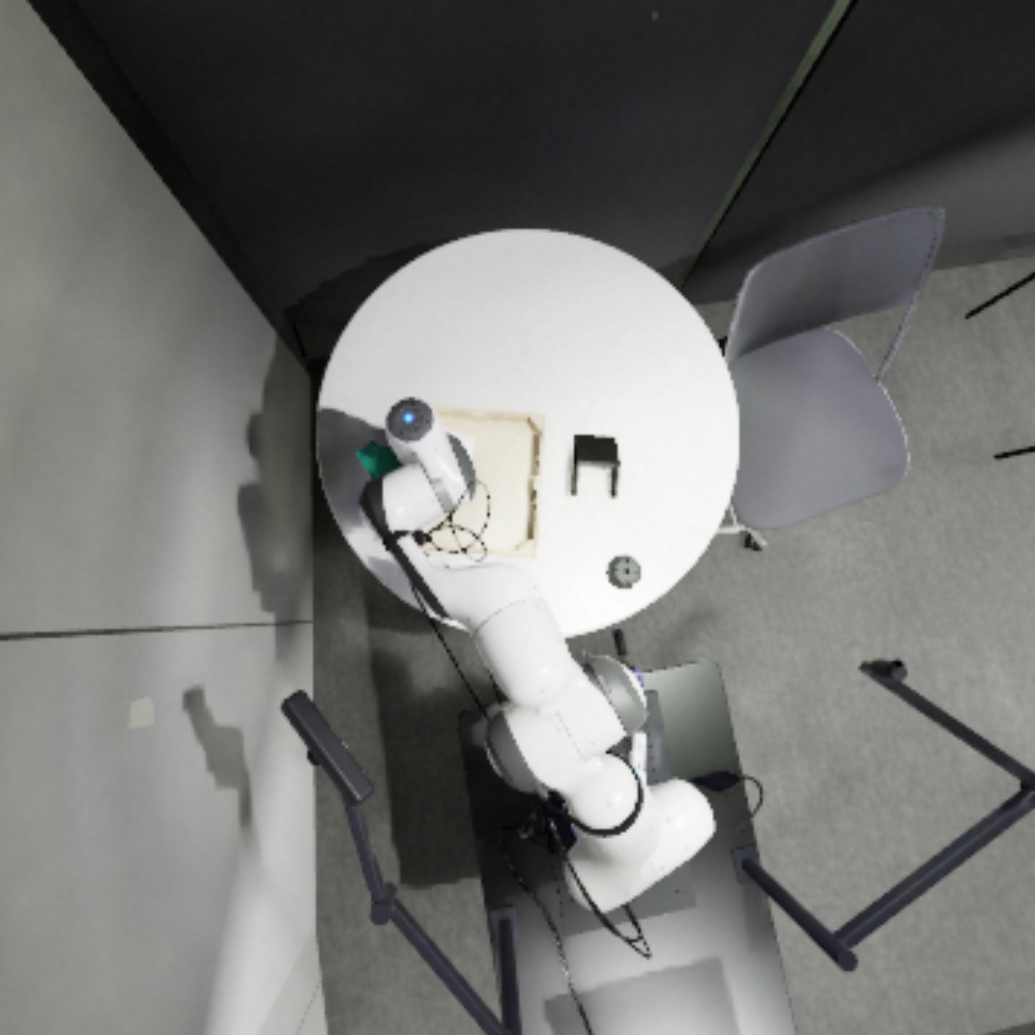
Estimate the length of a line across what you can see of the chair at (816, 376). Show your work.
Actual size ~ 70.8 cm
Edge pixels: (794, 524), (839, 226)
Size in the image = sqrt((839 - 794)**2 + (524 - 226)**2) = 301 px
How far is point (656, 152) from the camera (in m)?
1.626
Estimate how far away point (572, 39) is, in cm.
128.8
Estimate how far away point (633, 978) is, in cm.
131.8
